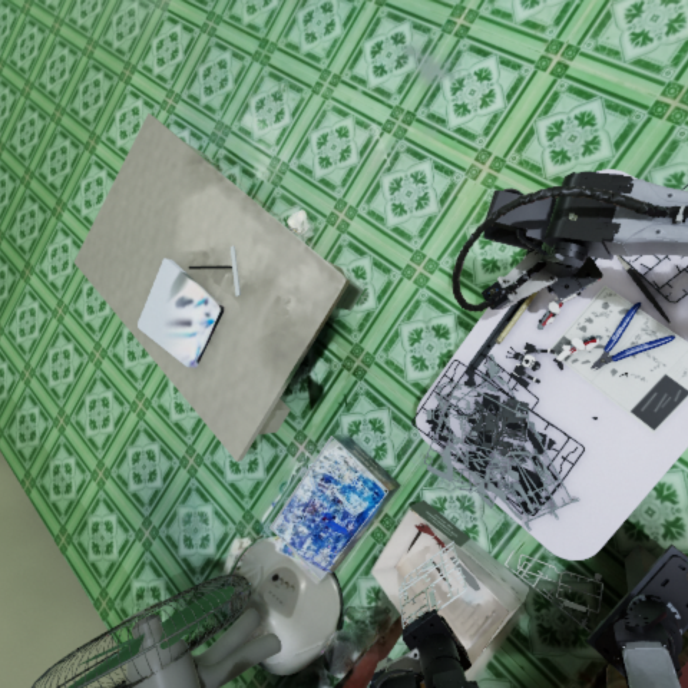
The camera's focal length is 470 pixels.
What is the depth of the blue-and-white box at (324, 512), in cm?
123.4
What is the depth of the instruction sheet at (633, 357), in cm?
74.6
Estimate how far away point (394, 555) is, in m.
1.152
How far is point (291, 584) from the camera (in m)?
1.231
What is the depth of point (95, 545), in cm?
161.3
